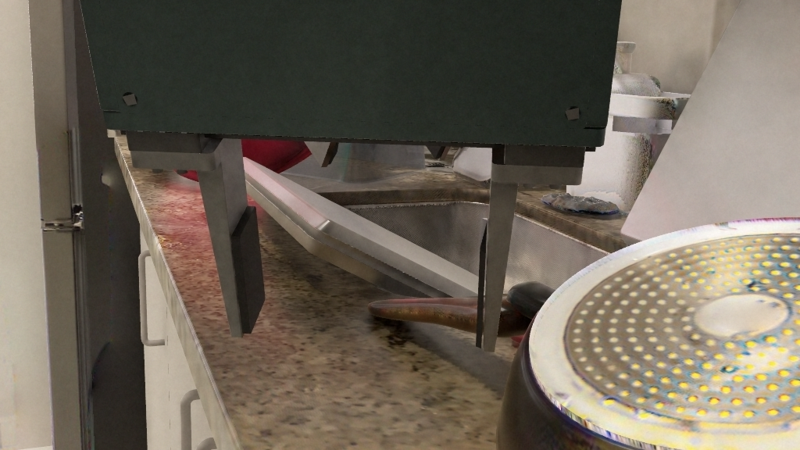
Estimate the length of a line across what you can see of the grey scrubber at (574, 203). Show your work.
Real span ≈ 9.4 cm
Endpoints: (541, 199), (619, 209)
Span in pixels = √((619 - 541)² + (209 - 199)²) = 79 px
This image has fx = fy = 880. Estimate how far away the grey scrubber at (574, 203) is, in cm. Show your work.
Depth = focal length × real span / span in pixels = 880 × 9.4 / 79 = 104.7 cm
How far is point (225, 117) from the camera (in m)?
0.263
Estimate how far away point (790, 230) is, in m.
0.430
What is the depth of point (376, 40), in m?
0.246
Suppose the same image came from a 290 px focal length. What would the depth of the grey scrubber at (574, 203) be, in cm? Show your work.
Depth = focal length × real span / span in pixels = 290 × 9.4 / 79 = 34.5 cm
